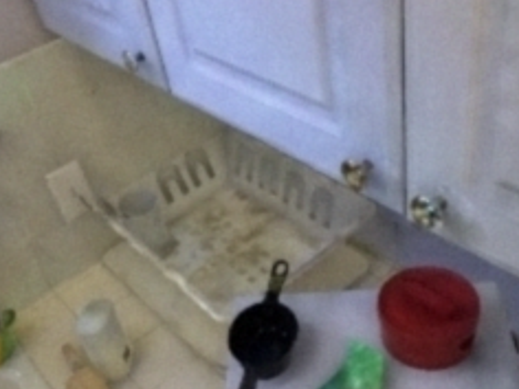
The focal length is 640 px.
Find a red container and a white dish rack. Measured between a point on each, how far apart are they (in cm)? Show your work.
Red container: pixel (423, 304), depth ≈ 76.0 cm
White dish rack: pixel (212, 282), depth ≈ 120.2 cm
Offset across the image ≈ 28.1 cm
Depth offset = 120.2 - 76.0 = 44.2 cm
Straight-line distance = √(offset across the image² + depth offset²) = √(28.1² + 44.2²) = 52.4 cm
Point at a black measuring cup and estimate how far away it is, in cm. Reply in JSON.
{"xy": [262, 335], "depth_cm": 83.3}
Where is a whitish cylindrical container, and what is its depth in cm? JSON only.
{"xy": [108, 352], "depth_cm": 103.5}
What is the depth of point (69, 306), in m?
1.242
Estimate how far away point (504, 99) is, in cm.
41.1
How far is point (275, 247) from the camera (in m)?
1.243
